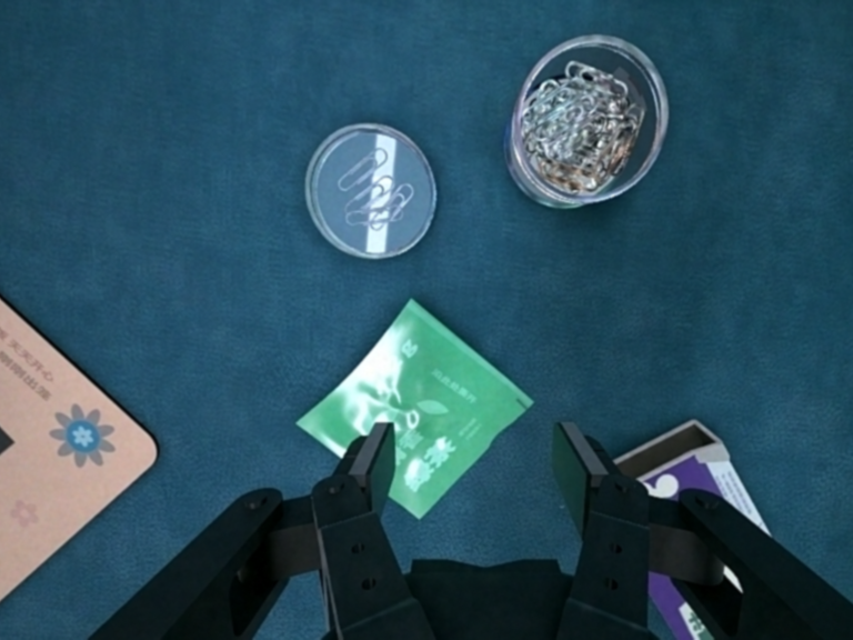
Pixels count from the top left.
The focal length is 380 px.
Q1. How much more forward travel do the fingers need to be level with the green sachet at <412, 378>? Use a full sentence.
A1. Measured along the approach axis, the fingertips are short of the green sachet by 4.9 centimeters.

Q2. Hey, is the clear round dish at <344, 158> within 20 centimeters of your fingertips right now?
A2. Yes

Q3. For the fingers to point straight at the green sachet, how much horizontal and vertical travel is needed? Use a full sentence.
A3. The sideways and vertical offset from the gripper's axis to the green sachet is 3.0 centimeters to the left and 1.0 centimeters up.

Q4. Is 38 centimeters more than the distance from the fingertips to the spot at pixel <695, 141>?
A4. Yes

Q5. the move, not forward, that aims the claw at the spot at pixel <204, 250>? Use a full sentence.
A5. You point straight at the spot at pixel <204, 250> after moving 13.3 centimeters to the left and 7.4 centimeters up.

Q6. Along the approach direction, how far is the spot at pixel <204, 250> past the fingertips? Use a full sentence.
A6. The spot at pixel <204, 250> lies ahead of the gripper tips, along the gripper axis, by 5.7 centimeters.

